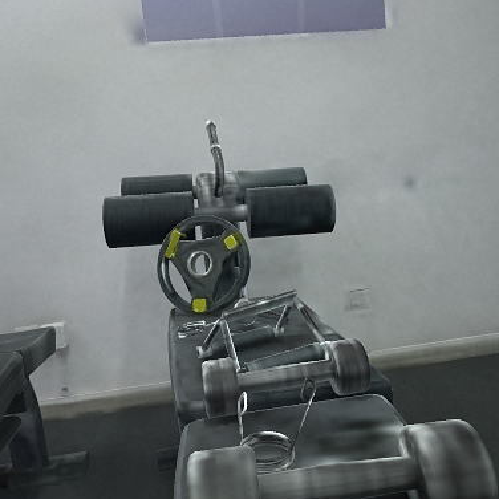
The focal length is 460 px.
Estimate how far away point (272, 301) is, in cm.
82.2
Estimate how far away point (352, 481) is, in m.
0.409
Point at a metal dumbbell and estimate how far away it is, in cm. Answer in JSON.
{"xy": [431, 479], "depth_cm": 39.3}
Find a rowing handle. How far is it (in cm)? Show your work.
Location: (220, 343)
Endpoints: (204, 341), (314, 323)
Apparent span = sqrt((314 - 204)^2 + (341 - 323)^2) = 111 px
Real span: about 20.1 cm
Distance = focal length * real span / apparent span = 460 * 20.1 / 111 = 83.3 cm
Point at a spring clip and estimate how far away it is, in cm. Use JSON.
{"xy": [291, 443], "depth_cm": 50.9}
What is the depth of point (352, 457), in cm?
51.3
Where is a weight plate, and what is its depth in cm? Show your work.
Location: (197, 288)
Endpoints: (203, 214), (203, 314)
Apparent span = 314 - 214 = 100 px
Real span: about 25.6 cm
Distance = focal length * real span / apparent span = 460 * 25.6 / 100 = 117.8 cm
